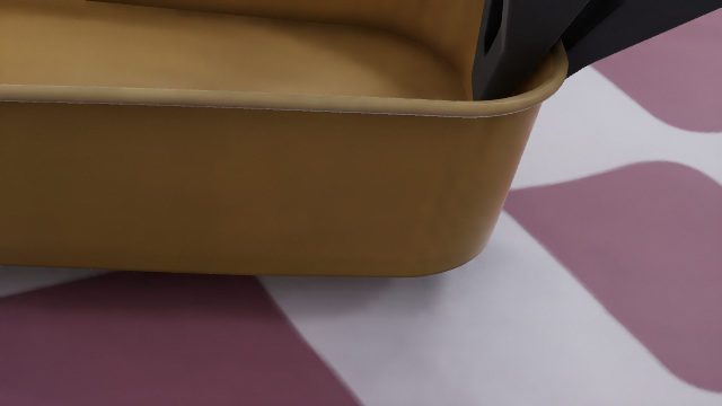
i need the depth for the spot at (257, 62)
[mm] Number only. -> 431
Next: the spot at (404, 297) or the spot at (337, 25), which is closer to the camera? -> spot at (404, 297)
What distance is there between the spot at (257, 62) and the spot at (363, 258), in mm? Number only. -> 81
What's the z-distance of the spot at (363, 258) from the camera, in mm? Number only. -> 372
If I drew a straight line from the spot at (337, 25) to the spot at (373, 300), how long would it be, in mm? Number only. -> 94
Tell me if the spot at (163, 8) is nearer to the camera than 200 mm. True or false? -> False
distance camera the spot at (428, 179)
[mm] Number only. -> 360
